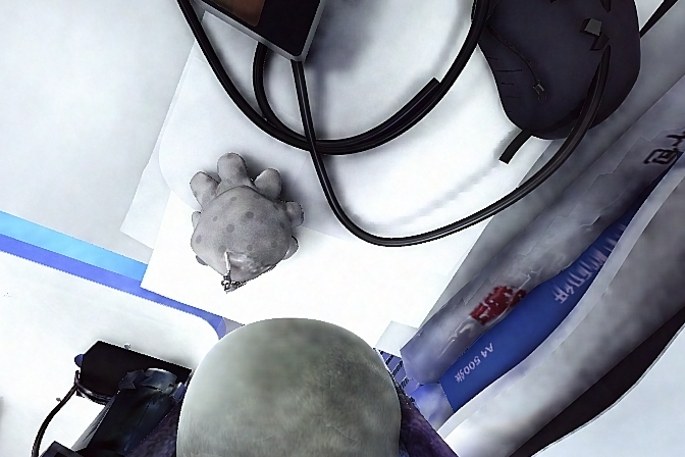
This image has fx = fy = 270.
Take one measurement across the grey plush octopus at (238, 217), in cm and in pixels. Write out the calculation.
Actual size ≈ 6.8 cm
Edge pixels: (191, 249), (281, 190)
Apparent size = √((281 − 191)² + (249 − 190)²) = 108 px
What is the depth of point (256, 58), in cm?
17.0
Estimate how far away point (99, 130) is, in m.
0.192
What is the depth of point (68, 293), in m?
0.239
